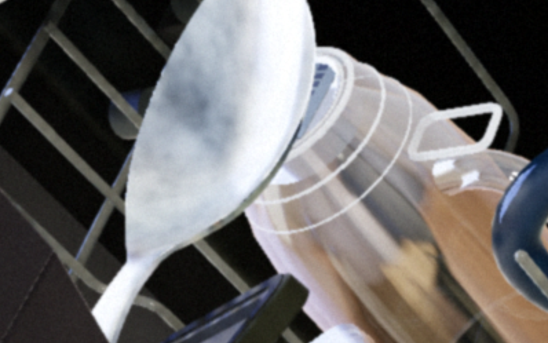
1. I'd like the distance from the camera to the spoon @ (226,58). Give it in inches. Leave out the unit.
11.8
2. Checking: how far is point (331,22) from my camera right now (inches)? Leave out the unit.
30.9
3. Does the camera see point (543,145) from a shorter distance than point (64,106)? Return a boolean.
False
4. How far away from the viewer does point (22,320) sit (inches)? Leave out the unit.
8.5
5. Let me know the depth of point (281,320). Give it in inches. Leave out the unit.
19.7
